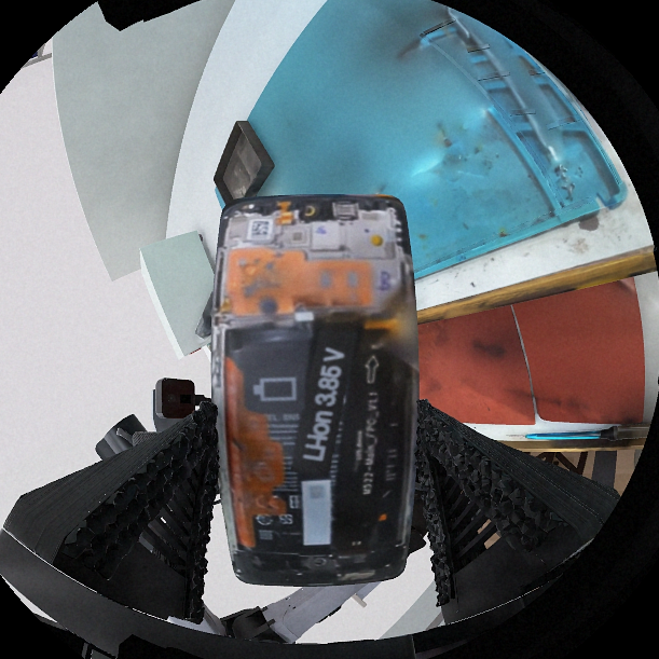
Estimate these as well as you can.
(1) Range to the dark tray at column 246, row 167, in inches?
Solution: It's about 12.3 in away.
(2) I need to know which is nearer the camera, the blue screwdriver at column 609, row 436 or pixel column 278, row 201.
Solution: Pixel column 278, row 201 is the nearer one.
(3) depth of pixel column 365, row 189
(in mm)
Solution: Its depth is about 212 mm.
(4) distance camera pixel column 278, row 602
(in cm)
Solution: Pixel column 278, row 602 sits about 26.3 cm away.
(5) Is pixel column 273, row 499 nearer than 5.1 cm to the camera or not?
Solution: No.
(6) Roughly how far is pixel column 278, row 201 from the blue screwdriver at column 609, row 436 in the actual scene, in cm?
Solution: The distance is about 31.9 cm.
